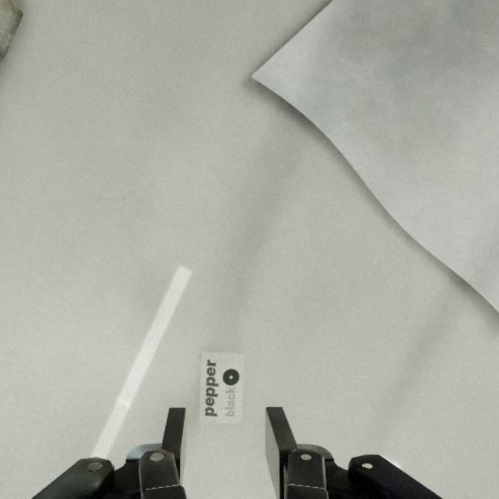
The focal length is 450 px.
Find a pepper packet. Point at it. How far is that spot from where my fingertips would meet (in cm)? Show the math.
Where the fingertips would meet: pixel (226, 430), depth ≈ 19.2 cm
Pepper packet: pixel (214, 410), depth ≈ 23.1 cm
Forward = object depth - fingertip depth = 23.1 - 19.2 = 3.9 cm
Right of the fingertips ≈ -0.5 cm
Down from the fingertips ≈ 0.7 cm
Total distance = √(forward² + right² + down²) = √(3.9² + (-0.5)² + 0.7²) = 4.0 cm
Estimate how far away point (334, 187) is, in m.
0.228
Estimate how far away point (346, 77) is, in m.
0.220
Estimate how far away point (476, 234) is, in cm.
22.4
